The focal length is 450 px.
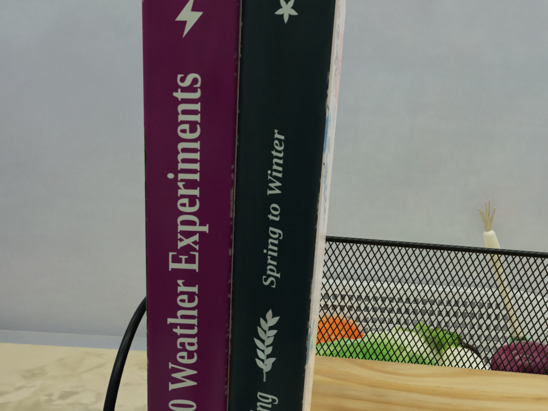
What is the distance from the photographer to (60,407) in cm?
47.1

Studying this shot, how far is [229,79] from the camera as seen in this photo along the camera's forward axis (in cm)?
11.5

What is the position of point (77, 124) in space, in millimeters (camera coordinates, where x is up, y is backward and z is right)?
(100, -544, -242)

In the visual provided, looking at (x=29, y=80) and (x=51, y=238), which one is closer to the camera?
(x=29, y=80)

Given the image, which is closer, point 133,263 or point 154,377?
point 154,377

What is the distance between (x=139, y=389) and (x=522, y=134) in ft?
1.80

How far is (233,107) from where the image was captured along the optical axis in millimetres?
117

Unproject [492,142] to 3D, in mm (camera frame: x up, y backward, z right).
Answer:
(78, -558, 270)

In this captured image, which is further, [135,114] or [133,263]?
[133,263]

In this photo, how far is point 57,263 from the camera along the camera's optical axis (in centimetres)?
58.3

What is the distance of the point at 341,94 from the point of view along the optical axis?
1.780 feet

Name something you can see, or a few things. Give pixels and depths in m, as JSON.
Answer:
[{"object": "book", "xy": [285, 192], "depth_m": 0.119}, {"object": "wooden shelf", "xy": [438, 383], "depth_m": 0.280}, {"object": "white vegetable", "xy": [490, 234], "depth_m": 0.514}]

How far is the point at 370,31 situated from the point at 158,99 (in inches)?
18.44

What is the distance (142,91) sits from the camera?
0.54 metres

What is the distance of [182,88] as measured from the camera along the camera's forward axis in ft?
0.38

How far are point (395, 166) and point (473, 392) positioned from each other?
0.34m

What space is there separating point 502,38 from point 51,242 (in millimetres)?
612

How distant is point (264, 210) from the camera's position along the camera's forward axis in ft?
0.40
